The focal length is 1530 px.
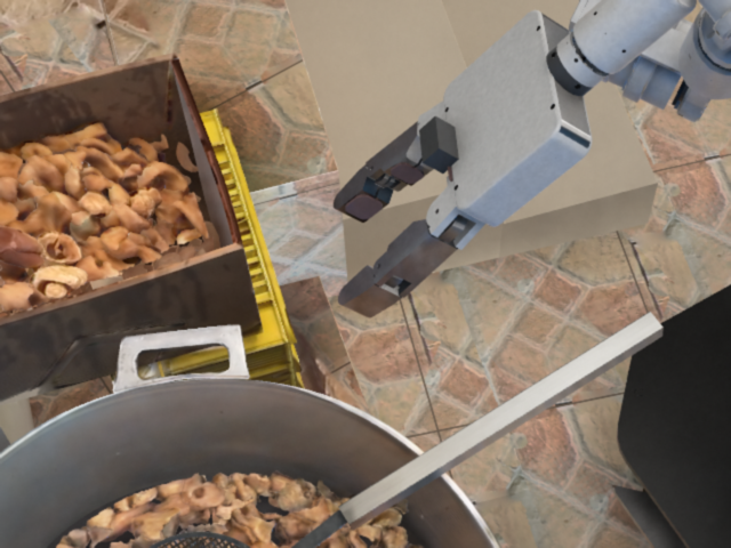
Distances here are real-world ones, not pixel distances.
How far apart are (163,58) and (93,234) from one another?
218 mm

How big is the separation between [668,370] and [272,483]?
28.61 inches

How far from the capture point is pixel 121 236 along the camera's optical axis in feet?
5.42

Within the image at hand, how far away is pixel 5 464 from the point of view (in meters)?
1.48

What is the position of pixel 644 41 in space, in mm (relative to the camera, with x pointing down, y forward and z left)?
(-186, 1226, -224)

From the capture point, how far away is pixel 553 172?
1.26m

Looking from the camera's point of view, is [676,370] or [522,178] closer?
[522,178]

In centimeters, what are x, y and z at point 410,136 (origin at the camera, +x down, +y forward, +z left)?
(-12.7, 141.3, -4.2)

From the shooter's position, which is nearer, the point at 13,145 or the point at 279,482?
the point at 279,482

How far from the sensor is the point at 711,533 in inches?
77.25

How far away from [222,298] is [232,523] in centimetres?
25.3

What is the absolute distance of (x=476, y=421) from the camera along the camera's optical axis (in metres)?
1.44

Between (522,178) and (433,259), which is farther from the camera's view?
(433,259)

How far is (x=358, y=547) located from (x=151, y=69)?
59.4 centimetres

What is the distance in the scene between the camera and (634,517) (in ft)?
6.90

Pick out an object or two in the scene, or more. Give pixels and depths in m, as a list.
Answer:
- long grey metal utensil (479, 437): 1.430 m
- loose fried rind (206, 497): 1.545 m

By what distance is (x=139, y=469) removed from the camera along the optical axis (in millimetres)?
1578

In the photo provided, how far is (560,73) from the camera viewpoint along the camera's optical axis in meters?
1.26
